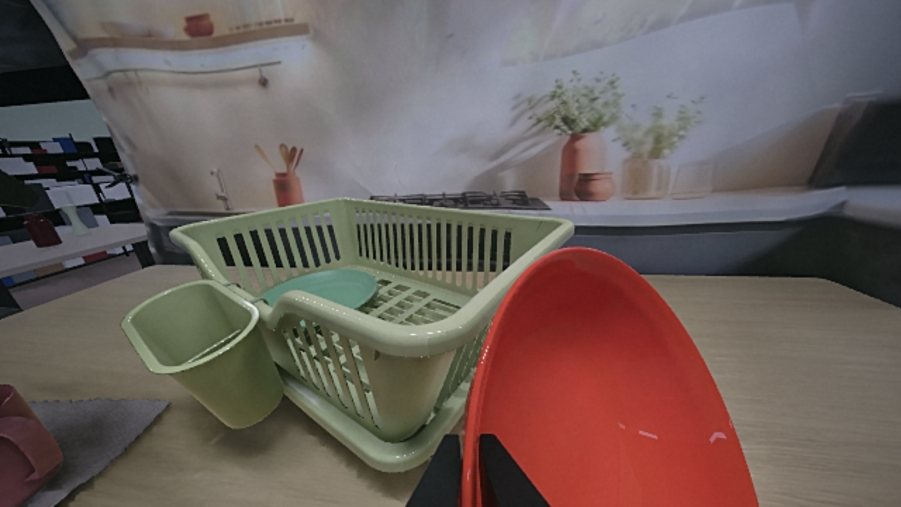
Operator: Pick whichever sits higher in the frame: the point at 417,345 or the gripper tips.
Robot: the point at 417,345
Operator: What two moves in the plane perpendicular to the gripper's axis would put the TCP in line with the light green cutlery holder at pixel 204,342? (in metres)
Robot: left: 0.265; down: 0.066
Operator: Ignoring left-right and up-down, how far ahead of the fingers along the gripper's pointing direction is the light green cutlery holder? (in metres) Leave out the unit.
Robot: 0.216
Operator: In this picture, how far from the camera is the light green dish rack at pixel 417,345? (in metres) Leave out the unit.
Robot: 0.138
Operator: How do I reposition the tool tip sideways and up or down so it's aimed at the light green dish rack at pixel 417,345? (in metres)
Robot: left: 0.021; up: 0.002
